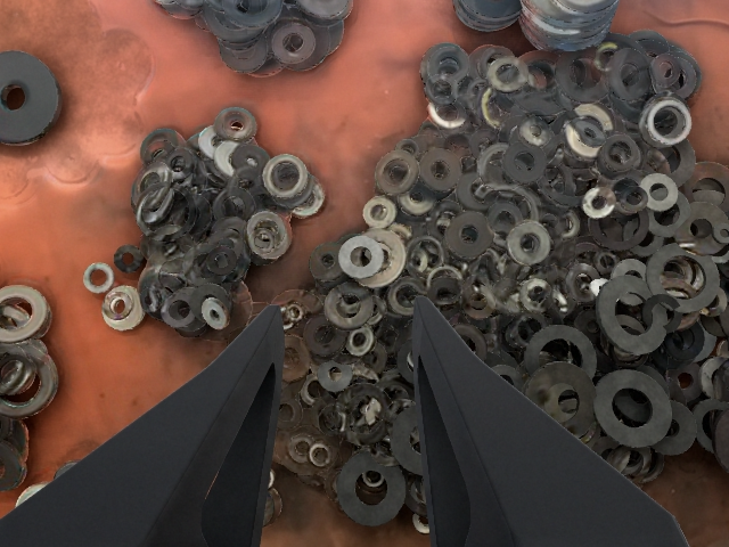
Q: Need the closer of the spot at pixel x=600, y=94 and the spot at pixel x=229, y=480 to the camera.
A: The spot at pixel x=229, y=480
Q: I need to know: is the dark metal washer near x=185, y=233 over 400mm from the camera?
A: No
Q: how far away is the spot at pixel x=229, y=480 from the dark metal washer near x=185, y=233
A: 102mm
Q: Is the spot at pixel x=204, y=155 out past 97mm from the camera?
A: Yes
